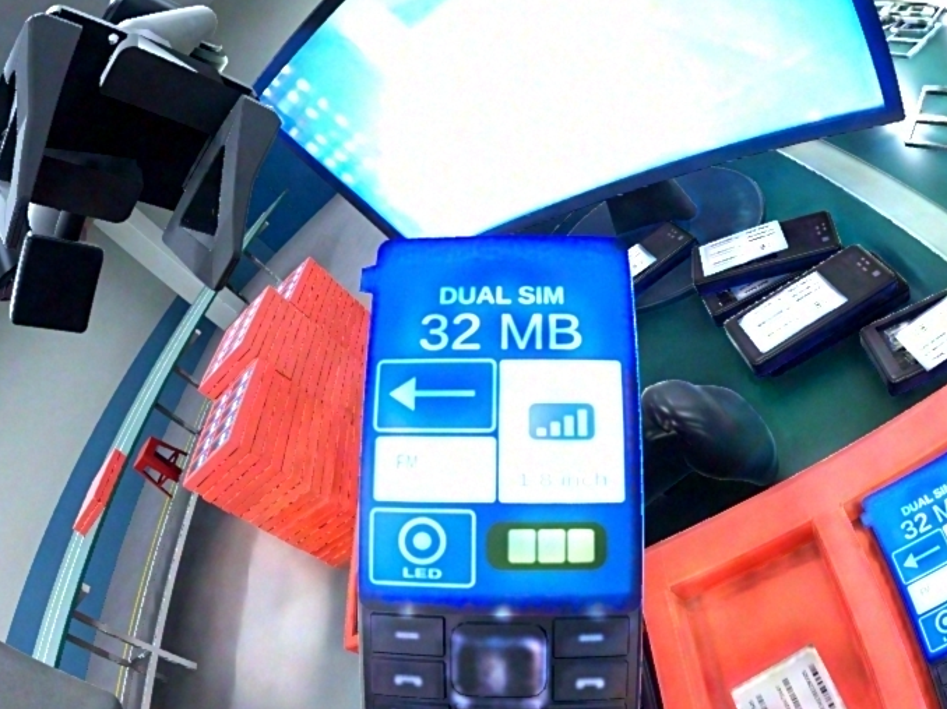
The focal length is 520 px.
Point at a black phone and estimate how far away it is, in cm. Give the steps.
Location: (509, 589)
Edges: (357, 542), (643, 542)
Apparent size = 643 − 357 = 286 px
True size ≈ 4.6 cm
Depth = focal length × true size / apparent size = 520 × 4.6 / 286 = 8.4 cm
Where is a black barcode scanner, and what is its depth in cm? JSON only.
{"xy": [706, 440], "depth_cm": 23.8}
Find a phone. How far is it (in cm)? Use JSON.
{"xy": [904, 289], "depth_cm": 25.1}
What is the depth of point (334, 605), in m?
1.71
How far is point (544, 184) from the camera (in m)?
0.40
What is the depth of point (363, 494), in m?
0.08
